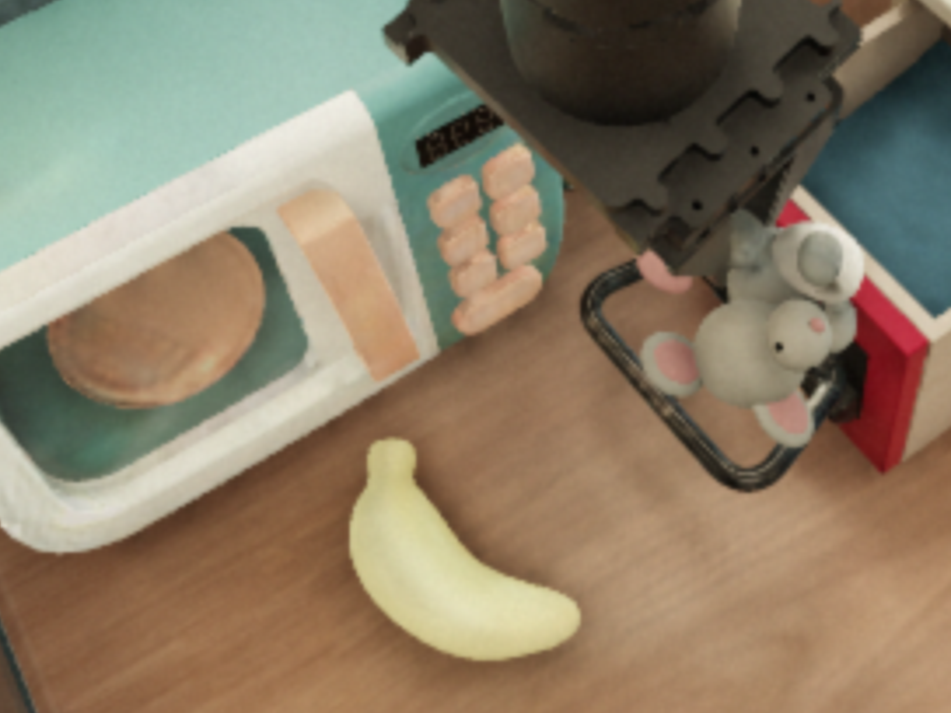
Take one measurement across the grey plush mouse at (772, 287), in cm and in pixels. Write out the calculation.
Physical size ≈ 5.5 cm
Edges: (722, 401), (800, 224)
Size in pixels = sqrt((800 - 722)^2 + (401 - 224)^2) = 193 px
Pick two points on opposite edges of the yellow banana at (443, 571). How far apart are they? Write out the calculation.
Physical size ≈ 7.8 cm
Edges: (362, 492), (527, 653)
Size in pixels = sqrt((527 - 362)^2 + (653 - 492)^2) = 231 px
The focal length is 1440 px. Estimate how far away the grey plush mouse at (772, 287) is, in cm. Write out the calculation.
Distance = focal length * physical size / size in pixels = 1440 * 5.5 / 193 = 41.0 cm
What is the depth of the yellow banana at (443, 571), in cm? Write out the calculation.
Distance = focal length * physical size / size in pixels = 1440 * 7.8 / 231 = 48.6 cm
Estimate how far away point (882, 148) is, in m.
0.534
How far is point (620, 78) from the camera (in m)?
0.321
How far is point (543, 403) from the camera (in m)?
0.536
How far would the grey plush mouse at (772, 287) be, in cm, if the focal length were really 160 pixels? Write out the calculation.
Distance = focal length * physical size / size in pixels = 160 * 5.5 / 193 = 4.6 cm
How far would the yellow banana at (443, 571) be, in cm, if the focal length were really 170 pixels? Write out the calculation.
Distance = focal length * physical size / size in pixels = 170 * 7.8 / 231 = 5.7 cm
